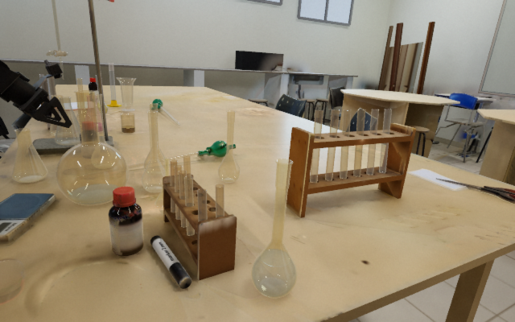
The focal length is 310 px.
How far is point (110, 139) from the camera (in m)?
0.993
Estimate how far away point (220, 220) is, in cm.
41.2
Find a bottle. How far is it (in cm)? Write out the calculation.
Position in the image: (124, 223)
Opposite edges: (124, 206), (127, 255)
Apparent span = √((127 - 124)² + (255 - 206)²) = 49 px
Actual span ≈ 7.5 cm
Distance from the camera = focal length · actual span / apparent span = 310 · 7.5 / 49 = 47.4 cm
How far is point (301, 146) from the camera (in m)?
0.588
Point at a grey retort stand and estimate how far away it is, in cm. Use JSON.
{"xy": [91, 8], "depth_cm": 85.6}
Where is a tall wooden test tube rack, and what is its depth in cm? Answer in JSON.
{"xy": [397, 134], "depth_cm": 69.3}
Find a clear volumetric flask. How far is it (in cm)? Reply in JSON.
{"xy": [271, 282], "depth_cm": 38.3}
